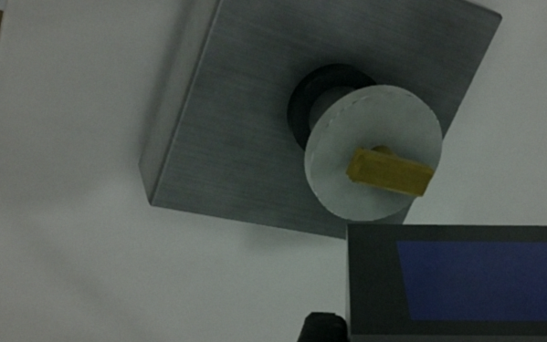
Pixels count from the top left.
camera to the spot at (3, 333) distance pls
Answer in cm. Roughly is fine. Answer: 24 centimeters
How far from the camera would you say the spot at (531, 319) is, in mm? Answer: 98 millimeters
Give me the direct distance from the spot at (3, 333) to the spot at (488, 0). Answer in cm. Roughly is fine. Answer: 19 centimeters
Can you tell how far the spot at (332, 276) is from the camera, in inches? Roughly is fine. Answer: 10 inches
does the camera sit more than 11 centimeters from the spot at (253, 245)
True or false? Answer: True
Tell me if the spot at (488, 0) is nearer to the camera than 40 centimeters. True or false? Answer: True
